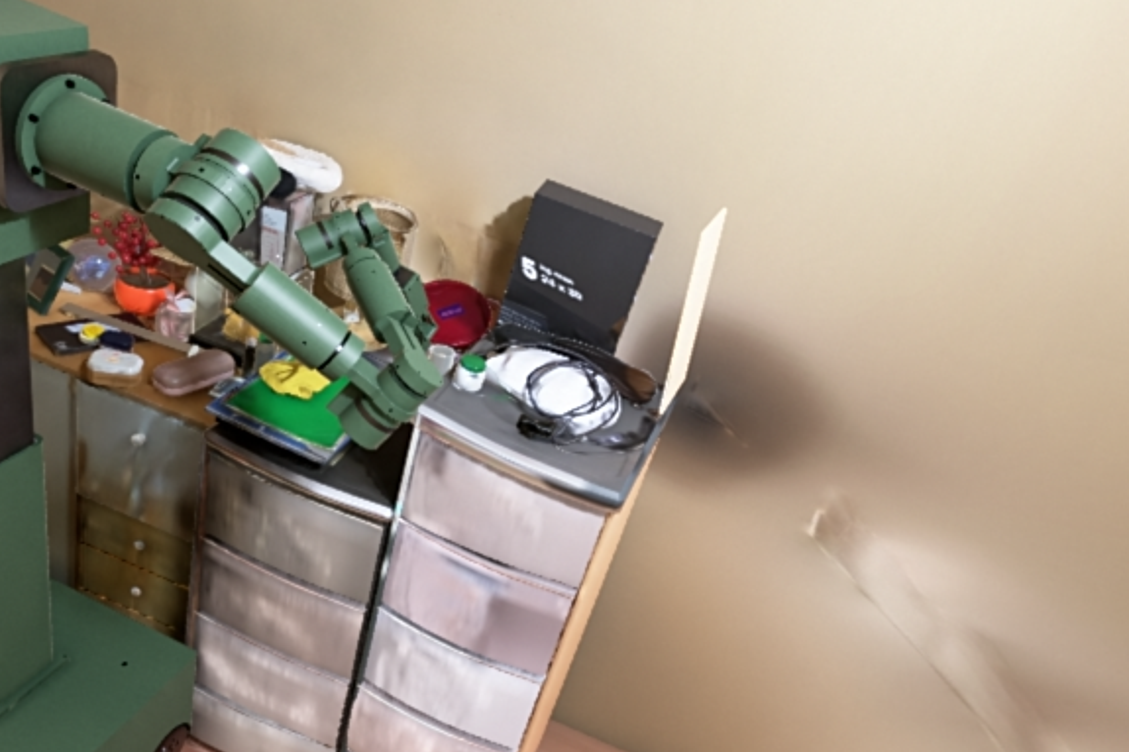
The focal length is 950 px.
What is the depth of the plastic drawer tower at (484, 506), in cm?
162.0
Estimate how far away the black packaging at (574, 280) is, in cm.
178.1
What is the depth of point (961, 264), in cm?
169.6
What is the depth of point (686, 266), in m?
1.829
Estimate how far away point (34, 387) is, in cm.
186.1
